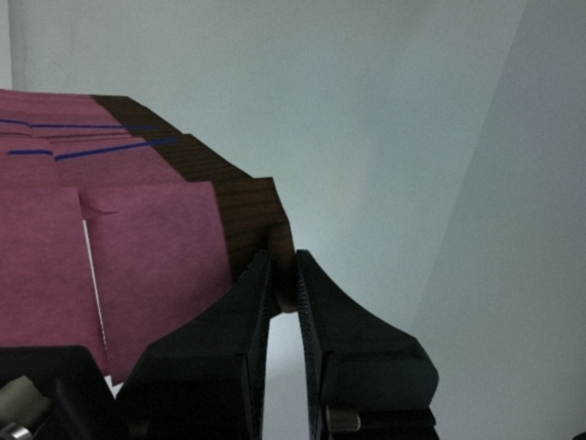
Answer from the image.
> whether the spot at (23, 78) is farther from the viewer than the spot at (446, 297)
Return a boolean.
false
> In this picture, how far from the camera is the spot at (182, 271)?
10.2 cm
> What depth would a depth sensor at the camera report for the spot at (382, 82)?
62.4 cm
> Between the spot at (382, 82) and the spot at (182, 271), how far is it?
70.8 cm
